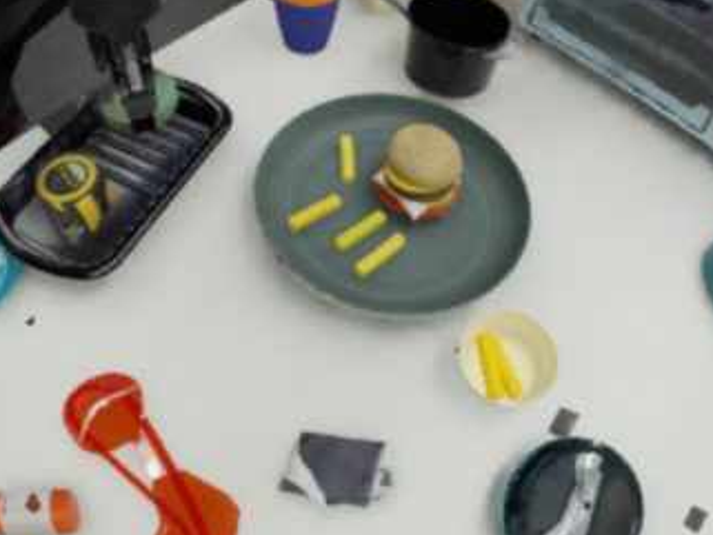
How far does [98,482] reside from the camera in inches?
16.79

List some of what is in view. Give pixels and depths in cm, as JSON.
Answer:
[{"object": "frying pan", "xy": [549, 529], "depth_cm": 41.1}]

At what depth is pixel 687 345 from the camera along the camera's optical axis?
0.540m

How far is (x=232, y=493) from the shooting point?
43.8cm

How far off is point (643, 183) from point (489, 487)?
37.5cm

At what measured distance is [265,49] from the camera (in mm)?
699

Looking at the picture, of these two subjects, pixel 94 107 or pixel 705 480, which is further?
pixel 94 107

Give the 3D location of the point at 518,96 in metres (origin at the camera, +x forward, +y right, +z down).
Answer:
(0.696, 0.190, -0.191)

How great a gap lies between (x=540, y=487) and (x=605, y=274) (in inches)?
9.15

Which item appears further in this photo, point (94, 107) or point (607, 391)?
point (94, 107)

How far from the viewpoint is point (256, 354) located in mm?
500

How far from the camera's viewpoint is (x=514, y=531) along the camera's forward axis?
41.3 cm

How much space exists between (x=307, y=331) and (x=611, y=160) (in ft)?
1.270

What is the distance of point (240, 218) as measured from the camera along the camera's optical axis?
56.8 centimetres

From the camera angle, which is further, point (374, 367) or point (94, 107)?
point (94, 107)

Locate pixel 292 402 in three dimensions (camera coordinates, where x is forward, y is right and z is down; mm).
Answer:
(481, -48, 105)

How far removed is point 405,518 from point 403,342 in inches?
5.67

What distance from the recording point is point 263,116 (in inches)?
25.19
